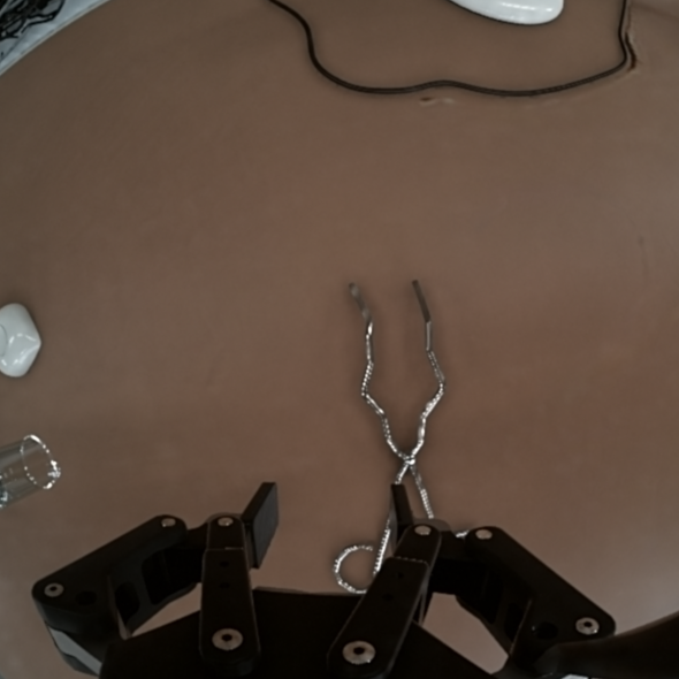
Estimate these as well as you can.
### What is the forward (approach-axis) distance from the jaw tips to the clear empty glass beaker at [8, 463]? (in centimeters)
4.1

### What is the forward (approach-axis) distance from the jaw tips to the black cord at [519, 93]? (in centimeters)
8.9

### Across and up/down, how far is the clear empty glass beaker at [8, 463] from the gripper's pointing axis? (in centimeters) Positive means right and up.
-27.4, -3.0

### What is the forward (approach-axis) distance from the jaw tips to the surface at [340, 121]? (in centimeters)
9.3

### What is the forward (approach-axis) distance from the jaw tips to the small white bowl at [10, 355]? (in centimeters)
7.1

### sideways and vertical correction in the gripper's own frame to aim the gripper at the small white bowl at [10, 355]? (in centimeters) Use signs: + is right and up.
-29.1, 5.6

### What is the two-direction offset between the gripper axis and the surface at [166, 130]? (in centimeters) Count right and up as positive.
-14.3, 23.5

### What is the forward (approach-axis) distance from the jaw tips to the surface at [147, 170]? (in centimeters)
9.3

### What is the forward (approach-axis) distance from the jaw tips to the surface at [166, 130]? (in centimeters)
9.3

